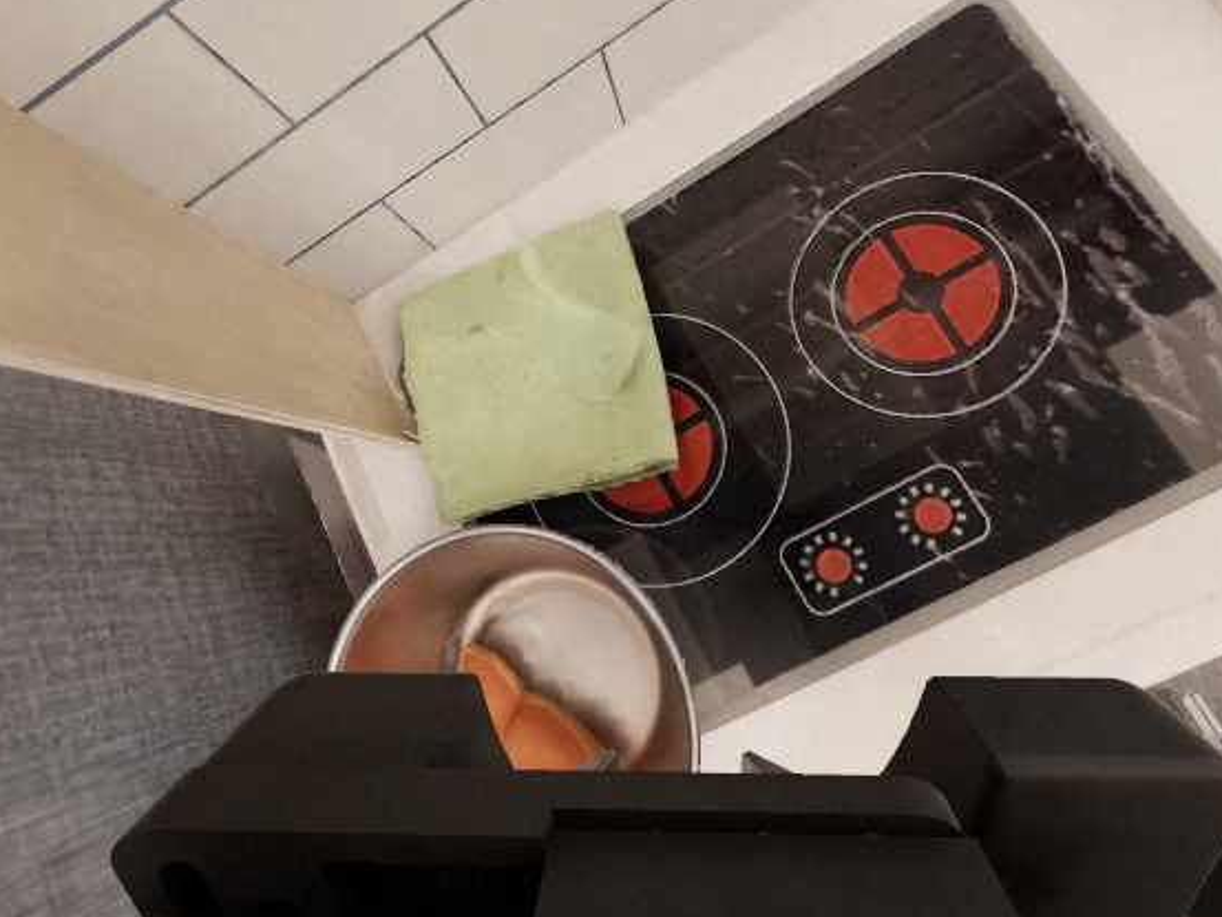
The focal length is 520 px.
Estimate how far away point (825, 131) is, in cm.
20.0
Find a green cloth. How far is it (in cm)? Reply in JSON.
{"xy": [580, 412], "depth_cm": 20.2}
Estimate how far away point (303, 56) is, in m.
0.148
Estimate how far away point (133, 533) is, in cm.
22.5
